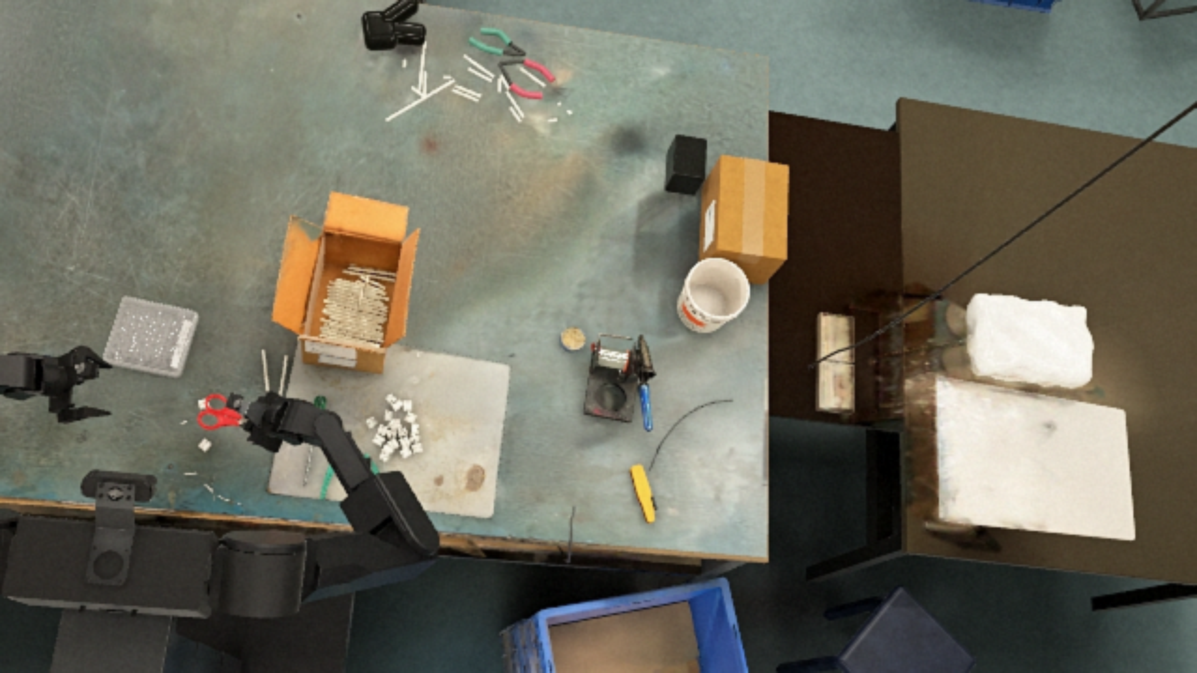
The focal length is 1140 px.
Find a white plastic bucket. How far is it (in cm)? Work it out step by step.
Position in the image: (722, 301)
Opposite edges: (696, 330), (731, 261)
Apparent span = √((731 - 696)² + (330 - 261)²) = 77 px
Actual span ≈ 17.1 cm
Distance = focal length × actual span / apparent span = 1140 × 17.1 / 77 = 253.2 cm
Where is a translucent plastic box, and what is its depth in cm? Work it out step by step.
Position in the image: (146, 335)
Opposite edges: (112, 328), (190, 346)
Apparent span = √((190 - 112)² + (346 - 328)²) = 80 px
Actual span ≈ 15.5 cm
Distance = focal length × actual span / apparent span = 1140 × 15.5 / 80 = 220.9 cm
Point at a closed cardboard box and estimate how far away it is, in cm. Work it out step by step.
Position in the image: (747, 206)
Opposite edges: (701, 218), (787, 220)
Apparent span = √((787 - 701)² + (220 - 218)²) = 86 px
Actual span ≈ 19.8 cm
Distance = focal length × actual span / apparent span = 1140 × 19.8 / 86 = 262.5 cm
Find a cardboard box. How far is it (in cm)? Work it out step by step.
Position in the image: (305, 253)
Opposite edges: (331, 367), (360, 196)
Apparent span = √((360 - 331)² + (367 - 196)²) = 173 px
Actual span ≈ 35.5 cm
Distance = focal length × actual span / apparent span = 1140 × 35.5 / 173 = 233.9 cm
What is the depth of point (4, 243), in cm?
232.3
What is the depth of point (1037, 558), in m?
2.605
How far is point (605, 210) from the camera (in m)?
2.599
